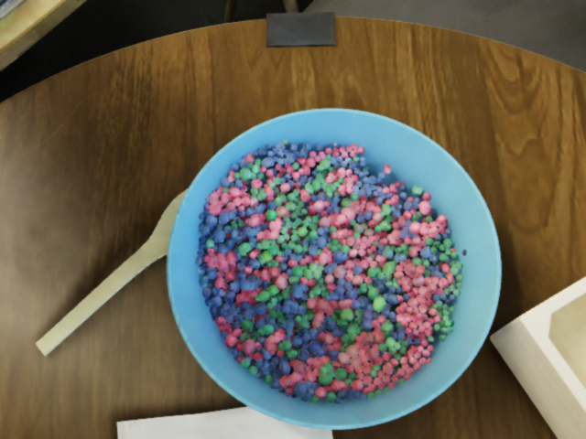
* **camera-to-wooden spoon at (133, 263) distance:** 39.5 cm
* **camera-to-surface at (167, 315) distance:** 39.5 cm
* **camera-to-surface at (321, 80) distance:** 44.7 cm
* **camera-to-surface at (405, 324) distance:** 34.2 cm
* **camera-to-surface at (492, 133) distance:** 42.8 cm
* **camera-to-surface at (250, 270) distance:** 35.8 cm
